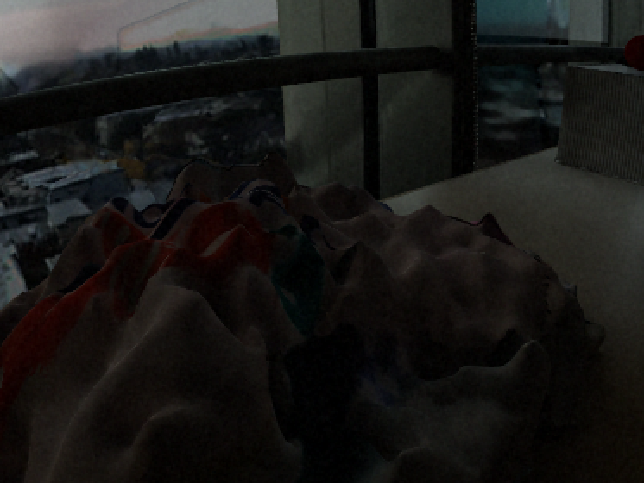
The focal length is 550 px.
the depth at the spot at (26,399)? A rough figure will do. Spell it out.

twenty-one centimetres

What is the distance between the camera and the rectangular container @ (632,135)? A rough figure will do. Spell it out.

seventy-two centimetres

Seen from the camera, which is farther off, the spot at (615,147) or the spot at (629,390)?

the spot at (615,147)

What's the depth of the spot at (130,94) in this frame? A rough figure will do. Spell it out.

fifty-two centimetres

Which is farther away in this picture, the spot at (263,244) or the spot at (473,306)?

the spot at (473,306)

